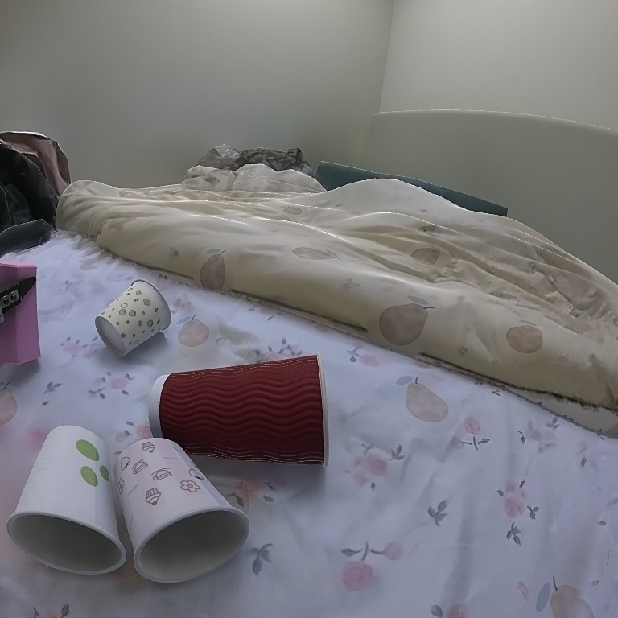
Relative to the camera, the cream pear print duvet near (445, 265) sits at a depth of 0.535 m.
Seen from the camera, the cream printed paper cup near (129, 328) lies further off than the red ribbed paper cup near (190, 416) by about 0.095 m.
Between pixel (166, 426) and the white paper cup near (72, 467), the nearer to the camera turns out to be the white paper cup near (72, 467).
